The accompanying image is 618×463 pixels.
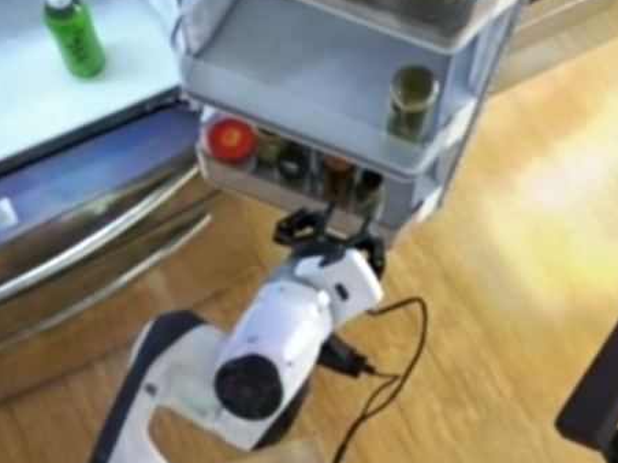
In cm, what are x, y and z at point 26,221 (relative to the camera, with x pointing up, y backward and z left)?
(1.5, -144.0, 43.7)

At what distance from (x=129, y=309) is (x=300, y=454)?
694 millimetres

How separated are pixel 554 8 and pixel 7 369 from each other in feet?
5.218

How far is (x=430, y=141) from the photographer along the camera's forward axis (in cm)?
100.5

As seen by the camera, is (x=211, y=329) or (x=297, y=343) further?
(x=211, y=329)

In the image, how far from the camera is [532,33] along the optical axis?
2406mm

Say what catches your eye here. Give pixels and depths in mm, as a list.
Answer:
- fridge drawer [82, 178]: 1466 mm

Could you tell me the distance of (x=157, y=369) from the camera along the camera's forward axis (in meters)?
0.910

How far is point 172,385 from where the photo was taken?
0.933 meters

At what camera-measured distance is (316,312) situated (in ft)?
3.058

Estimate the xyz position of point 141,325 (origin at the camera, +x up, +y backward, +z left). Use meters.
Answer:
(-0.220, -2.148, 0.389)

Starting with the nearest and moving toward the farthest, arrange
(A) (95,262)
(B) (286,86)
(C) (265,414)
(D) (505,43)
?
(C) (265,414) < (D) (505,43) < (B) (286,86) < (A) (95,262)

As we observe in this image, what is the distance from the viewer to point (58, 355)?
6.693 feet

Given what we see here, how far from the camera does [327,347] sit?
40.58 inches

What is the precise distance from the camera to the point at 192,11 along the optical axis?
1068 mm

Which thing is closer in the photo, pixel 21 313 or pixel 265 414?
pixel 265 414

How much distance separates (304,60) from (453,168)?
26.0cm

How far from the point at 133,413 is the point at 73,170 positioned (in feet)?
2.318
